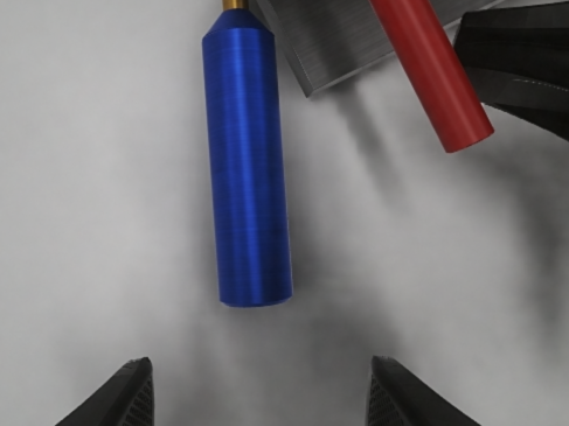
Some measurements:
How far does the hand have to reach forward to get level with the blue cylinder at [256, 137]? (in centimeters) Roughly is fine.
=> Approx. 7 centimeters
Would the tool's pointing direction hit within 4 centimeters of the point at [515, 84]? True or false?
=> False
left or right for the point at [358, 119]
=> Right
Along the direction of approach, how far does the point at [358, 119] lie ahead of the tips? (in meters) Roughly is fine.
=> Approx. 0.10 meters
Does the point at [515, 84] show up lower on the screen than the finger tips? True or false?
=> False
